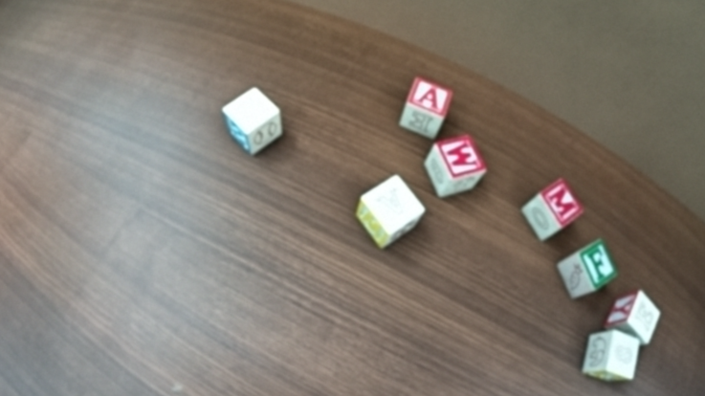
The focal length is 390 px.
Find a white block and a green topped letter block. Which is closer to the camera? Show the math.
White block: at (252, 126), depth ≈ 26.6 cm
Green topped letter block: at (587, 267), depth ≈ 22.1 cm
Depths: 22.1 < 26.6
Answer: green topped letter block
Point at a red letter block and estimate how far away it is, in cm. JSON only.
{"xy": [451, 163], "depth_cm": 25.4}
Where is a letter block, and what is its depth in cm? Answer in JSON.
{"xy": [627, 315], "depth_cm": 20.8}
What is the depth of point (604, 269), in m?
0.221
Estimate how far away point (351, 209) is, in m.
0.275
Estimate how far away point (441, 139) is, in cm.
29.7
